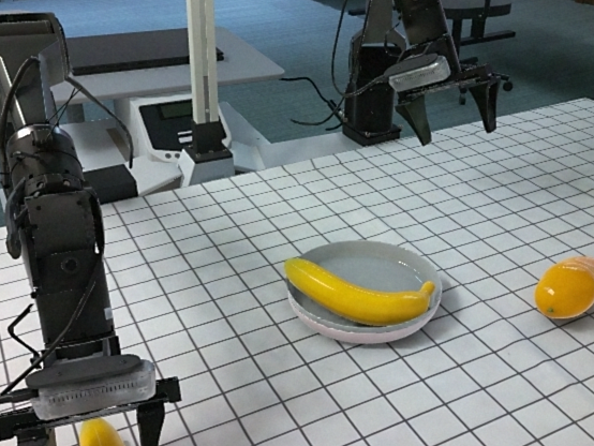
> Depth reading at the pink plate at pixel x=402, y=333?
Approx. 74.8cm
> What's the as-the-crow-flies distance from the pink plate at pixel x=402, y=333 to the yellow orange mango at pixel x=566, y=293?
Approx. 18.8cm
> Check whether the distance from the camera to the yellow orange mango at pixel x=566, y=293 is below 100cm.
Yes
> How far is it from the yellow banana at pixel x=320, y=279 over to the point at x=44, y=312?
Approx. 31.9cm
